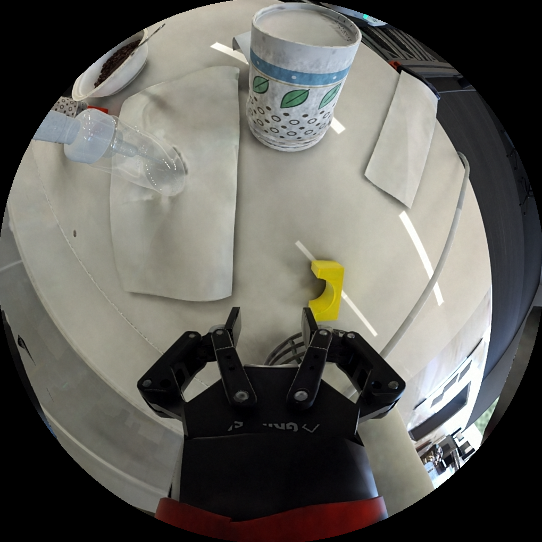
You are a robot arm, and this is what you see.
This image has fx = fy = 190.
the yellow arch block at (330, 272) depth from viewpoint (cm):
18.1
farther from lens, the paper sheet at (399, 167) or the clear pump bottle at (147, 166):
paper sheet
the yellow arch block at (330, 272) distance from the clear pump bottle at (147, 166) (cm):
19.6
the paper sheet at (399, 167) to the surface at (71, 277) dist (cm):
50.0
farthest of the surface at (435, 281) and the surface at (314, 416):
surface at (435, 281)
